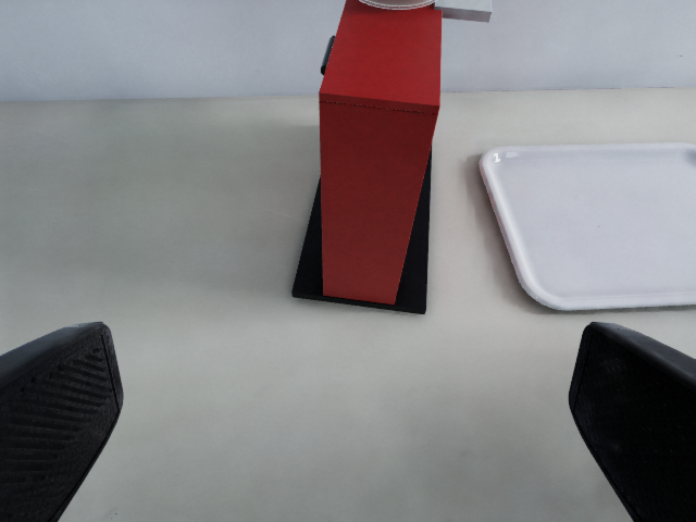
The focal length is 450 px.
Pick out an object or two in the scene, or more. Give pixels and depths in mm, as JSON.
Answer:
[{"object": "red bin", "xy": [359, 96], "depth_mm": 213}, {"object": "white tray", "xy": [611, 252], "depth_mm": 406}]

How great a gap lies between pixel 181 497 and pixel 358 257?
192 mm

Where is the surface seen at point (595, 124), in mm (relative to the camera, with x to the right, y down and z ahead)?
(289, -159, 522)

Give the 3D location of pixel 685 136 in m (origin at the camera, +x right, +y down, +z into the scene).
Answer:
(0.388, -0.143, 0.514)

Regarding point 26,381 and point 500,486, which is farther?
point 500,486

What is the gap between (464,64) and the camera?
20.56 inches

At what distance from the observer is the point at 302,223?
41.8 cm

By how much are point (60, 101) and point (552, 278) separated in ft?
1.83

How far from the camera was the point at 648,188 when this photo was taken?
1.499 ft

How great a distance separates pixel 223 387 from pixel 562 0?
0.51 m

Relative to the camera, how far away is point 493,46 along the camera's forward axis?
0.51 meters

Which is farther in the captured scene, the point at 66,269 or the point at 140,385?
the point at 66,269

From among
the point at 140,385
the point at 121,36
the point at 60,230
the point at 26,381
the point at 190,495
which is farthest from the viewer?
the point at 121,36

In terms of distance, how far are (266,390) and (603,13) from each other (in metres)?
0.52

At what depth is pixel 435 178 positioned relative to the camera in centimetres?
46.0

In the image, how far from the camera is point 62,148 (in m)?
0.47

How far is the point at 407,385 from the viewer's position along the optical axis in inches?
13.00

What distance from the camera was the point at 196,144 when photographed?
47.9cm
